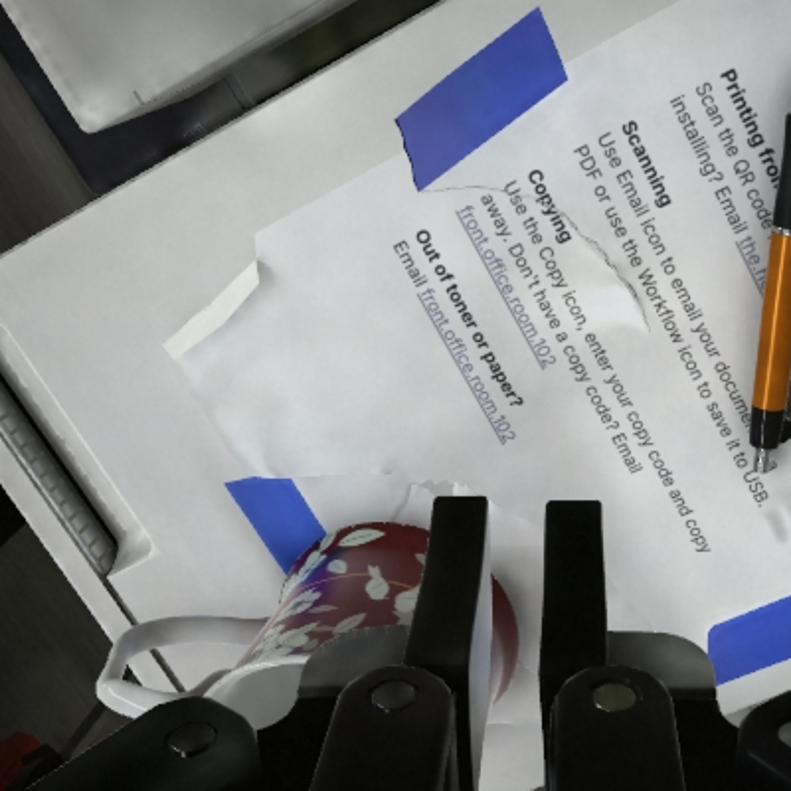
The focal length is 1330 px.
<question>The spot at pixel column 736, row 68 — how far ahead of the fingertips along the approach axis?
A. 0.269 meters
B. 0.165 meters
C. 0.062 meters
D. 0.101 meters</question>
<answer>A</answer>
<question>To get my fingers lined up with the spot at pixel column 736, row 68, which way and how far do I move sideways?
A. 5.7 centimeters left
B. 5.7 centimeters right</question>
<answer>B</answer>
